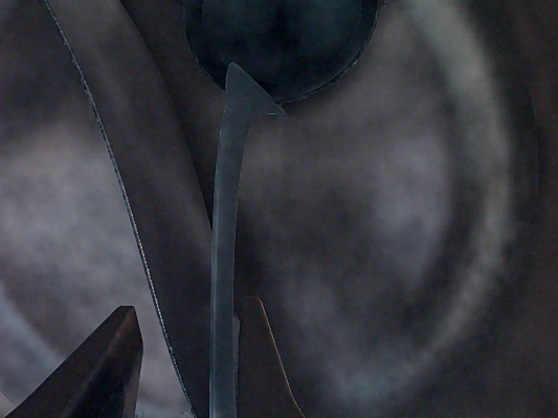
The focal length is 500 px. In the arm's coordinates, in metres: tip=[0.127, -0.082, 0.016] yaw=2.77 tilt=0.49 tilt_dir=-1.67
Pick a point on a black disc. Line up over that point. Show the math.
Black disc: pixel (263, 63)
Spot straight below the gripper: (265, 224)
Error right in the picture ≈ 0.001 m
Error up in the picture ≈ 0.063 m
Picture right, in the arm's axes = (cos(yaw), sin(yaw)) = (cos(2.77), sin(2.77)) = (-0.932, 0.363)
Picture up, in the arm's axes = (-sin(yaw), cos(yaw)) = (-0.363, -0.932)
Move = error right * picture right + error up * picture up = 0.001 * (-0.932, 0.363) + 0.063 * (-0.363, -0.932) = (-0.024, -0.058) m
Goal = tip + move = (0.127, -0.082) + (-0.024, -0.058) = (0.103, -0.140) m
Distance to move = sqrt((-0.024)^2 + (-0.058)^2) = 0.063 m
Already lined up (within 0.02 m)? 0.063 >= 0.02, so no
